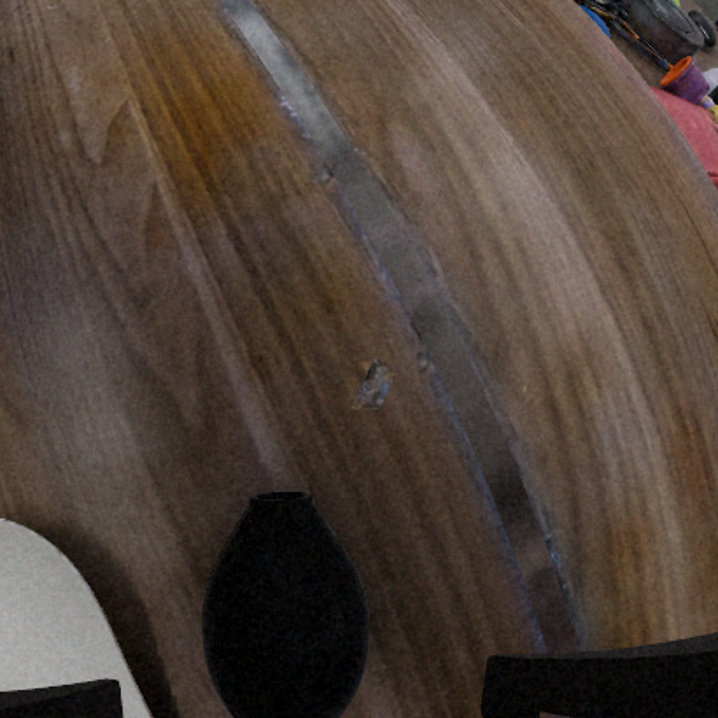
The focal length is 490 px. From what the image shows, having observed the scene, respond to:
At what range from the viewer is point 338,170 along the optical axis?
20.7 cm

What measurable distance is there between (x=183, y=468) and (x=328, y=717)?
100mm

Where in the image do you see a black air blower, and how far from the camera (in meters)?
(272,580), 0.118 meters

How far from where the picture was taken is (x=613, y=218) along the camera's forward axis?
9.31 inches

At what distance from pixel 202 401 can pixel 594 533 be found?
0.18m

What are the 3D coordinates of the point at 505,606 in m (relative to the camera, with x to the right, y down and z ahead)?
(0.064, 0.100, 0.178)

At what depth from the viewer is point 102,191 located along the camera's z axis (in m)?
0.18

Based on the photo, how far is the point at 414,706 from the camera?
0.16 m

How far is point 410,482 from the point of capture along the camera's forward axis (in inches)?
7.14

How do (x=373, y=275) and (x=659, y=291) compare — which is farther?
(x=659, y=291)

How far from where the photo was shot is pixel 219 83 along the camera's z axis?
0.21 meters

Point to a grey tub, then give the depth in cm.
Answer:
(678, 41), 50.1 cm

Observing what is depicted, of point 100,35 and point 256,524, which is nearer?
point 256,524

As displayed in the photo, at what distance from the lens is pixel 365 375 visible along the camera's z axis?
0.19 meters

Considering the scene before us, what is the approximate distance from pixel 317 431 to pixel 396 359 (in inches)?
1.65

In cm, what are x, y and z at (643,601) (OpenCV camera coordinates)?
(14.5, 11.4, 19.1)

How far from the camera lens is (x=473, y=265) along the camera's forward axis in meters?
0.21

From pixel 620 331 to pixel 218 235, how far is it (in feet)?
0.64

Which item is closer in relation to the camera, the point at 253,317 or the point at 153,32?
the point at 253,317
